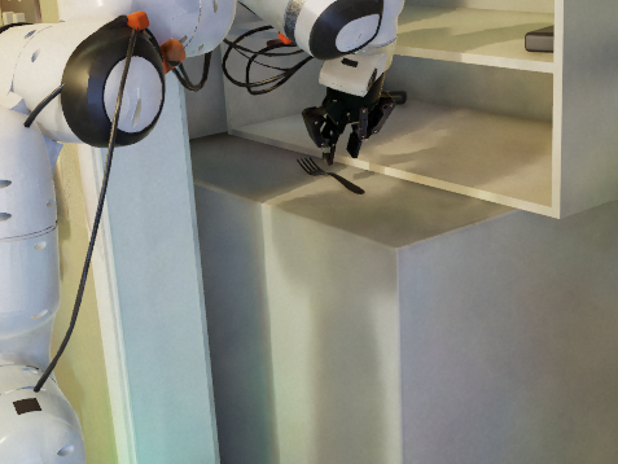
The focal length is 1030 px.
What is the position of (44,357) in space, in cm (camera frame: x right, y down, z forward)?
(-26.2, 12.4, 102.1)

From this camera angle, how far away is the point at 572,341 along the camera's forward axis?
58.69 inches

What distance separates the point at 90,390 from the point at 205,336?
0.625 ft

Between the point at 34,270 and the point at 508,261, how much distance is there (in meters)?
0.676

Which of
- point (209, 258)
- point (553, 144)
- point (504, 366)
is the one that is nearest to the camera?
point (553, 144)

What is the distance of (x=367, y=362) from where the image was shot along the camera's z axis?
1.330 metres

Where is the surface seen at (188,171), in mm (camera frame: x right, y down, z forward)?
(-155, -77, 1321)

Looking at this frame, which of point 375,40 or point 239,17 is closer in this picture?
point 375,40

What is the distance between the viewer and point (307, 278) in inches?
54.96

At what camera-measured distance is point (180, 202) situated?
131.9 centimetres

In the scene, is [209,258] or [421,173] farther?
[209,258]

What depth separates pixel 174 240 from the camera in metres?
1.324

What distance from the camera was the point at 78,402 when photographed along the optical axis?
148.6cm

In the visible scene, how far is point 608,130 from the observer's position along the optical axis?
4.344 ft

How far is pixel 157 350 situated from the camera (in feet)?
4.404

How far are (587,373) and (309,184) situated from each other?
0.502m

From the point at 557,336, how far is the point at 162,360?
56.0 cm

